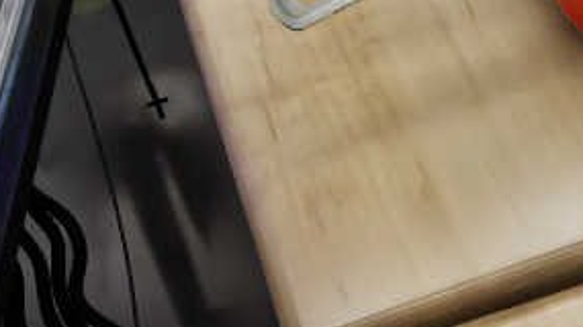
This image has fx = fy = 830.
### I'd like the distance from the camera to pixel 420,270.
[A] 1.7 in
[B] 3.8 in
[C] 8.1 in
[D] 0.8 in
C

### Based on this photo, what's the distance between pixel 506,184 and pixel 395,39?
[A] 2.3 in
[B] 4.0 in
A

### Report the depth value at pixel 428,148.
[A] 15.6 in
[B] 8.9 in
B

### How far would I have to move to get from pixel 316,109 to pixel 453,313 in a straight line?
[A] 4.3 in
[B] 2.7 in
B

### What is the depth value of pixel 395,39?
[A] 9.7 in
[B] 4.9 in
A

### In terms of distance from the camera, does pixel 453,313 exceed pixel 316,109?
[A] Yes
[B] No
B

